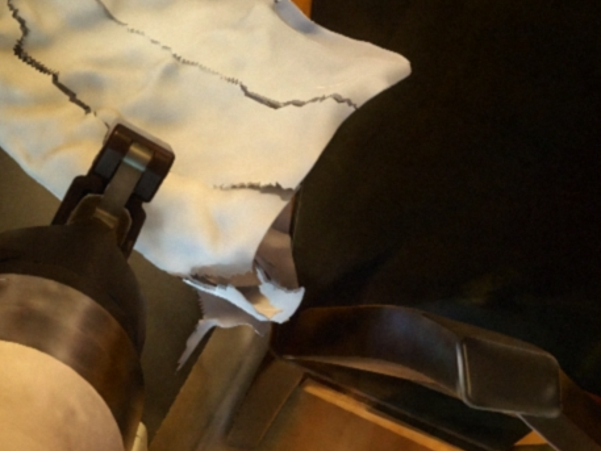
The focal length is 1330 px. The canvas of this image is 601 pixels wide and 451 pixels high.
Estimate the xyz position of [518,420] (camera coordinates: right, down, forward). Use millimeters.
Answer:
(181, 162, 1094)

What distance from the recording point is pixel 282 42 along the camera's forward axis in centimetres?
67.8

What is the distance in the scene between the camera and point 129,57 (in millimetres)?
664

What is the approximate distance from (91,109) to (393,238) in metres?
0.51

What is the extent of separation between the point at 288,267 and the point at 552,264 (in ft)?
1.50

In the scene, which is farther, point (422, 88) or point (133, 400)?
point (422, 88)

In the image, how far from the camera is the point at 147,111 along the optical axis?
0.65 meters

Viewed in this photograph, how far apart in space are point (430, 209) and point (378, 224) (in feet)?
0.16

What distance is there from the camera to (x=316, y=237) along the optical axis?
1.11 metres

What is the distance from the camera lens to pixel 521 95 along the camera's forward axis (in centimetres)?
116.7

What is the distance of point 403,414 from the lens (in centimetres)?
110.3

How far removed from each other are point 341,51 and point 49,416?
353mm

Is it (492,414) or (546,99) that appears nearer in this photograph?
(492,414)

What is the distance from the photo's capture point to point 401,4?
3.843ft

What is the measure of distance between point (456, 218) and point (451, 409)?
0.534ft

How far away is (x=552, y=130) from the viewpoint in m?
1.16

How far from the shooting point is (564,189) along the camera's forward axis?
3.776ft

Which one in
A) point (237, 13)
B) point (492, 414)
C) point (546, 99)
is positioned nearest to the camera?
point (237, 13)

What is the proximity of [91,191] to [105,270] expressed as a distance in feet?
0.26

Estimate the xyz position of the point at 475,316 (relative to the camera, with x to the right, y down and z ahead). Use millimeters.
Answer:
(147, 76, 1110)

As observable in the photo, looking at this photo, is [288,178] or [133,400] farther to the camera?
[288,178]

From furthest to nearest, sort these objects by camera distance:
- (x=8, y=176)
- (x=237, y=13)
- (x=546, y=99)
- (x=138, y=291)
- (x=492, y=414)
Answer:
(x=546, y=99)
(x=492, y=414)
(x=8, y=176)
(x=237, y=13)
(x=138, y=291)

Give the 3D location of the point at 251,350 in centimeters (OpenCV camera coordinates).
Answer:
(-5.6, 14.4, 153.2)
